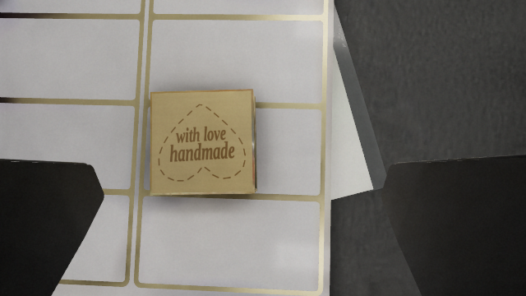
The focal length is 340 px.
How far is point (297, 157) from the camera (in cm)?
18.8
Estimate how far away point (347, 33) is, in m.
0.197
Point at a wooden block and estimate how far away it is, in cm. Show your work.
Position in the image: (214, 161)
Endpoints: (150, 143), (256, 141)
Span in the image = sqrt((256 - 150)^2 + (143 - 141)^2) = 106 px
Real span: about 5.2 cm
Depth = focal length * real span / span in the image = 340 * 5.2 / 106 = 16.7 cm
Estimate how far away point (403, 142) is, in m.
0.191
